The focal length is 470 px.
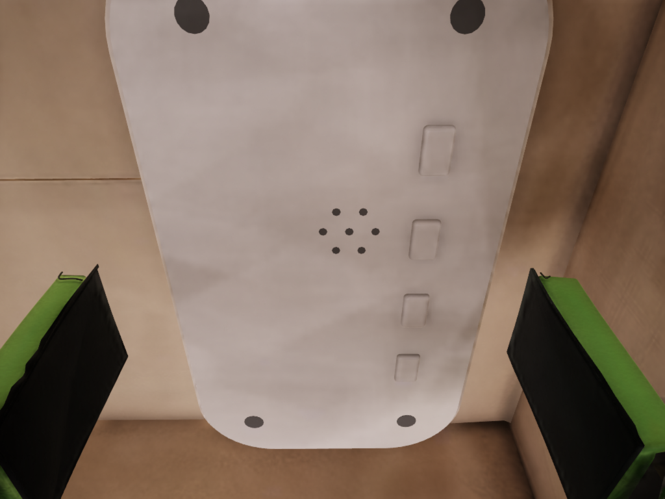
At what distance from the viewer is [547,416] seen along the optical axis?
0.277ft

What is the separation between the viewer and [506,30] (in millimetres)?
76

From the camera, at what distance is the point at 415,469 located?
0.636 ft

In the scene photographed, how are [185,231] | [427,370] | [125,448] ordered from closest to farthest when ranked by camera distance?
[185,231], [427,370], [125,448]

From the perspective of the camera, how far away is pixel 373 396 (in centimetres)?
12.9

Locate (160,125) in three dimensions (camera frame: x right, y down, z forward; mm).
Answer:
(-31, -22, 85)

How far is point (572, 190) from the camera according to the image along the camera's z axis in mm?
144

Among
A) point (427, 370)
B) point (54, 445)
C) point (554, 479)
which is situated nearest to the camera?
point (54, 445)

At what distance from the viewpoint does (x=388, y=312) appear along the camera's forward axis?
0.111 m

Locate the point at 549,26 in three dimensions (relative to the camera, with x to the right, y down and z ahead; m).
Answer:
(0.035, -0.036, 0.076)

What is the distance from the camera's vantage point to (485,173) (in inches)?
3.57

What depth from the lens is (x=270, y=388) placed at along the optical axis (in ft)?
0.415

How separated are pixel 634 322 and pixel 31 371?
0.136 meters

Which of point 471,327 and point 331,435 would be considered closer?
point 471,327

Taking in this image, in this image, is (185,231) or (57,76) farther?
(57,76)

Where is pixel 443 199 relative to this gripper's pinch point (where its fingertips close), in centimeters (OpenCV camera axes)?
(2.6, -1.7, -1.4)

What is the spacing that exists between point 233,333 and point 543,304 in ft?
0.230

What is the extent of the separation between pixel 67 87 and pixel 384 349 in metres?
0.111

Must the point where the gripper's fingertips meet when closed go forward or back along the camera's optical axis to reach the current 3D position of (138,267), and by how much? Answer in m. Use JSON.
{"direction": "forward", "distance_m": 0.055}

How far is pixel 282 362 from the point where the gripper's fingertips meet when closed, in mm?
28

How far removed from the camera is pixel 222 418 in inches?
5.27

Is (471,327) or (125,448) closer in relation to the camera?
(471,327)

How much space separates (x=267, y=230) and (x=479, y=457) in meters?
0.156

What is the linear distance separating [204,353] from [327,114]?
6.9 centimetres

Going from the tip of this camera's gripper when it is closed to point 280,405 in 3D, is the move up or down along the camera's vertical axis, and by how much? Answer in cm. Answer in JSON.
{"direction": "down", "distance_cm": 3.7}

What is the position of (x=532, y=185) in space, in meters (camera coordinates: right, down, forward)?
(0.061, -0.019, 0.142)

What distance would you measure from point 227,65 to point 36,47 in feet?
0.251
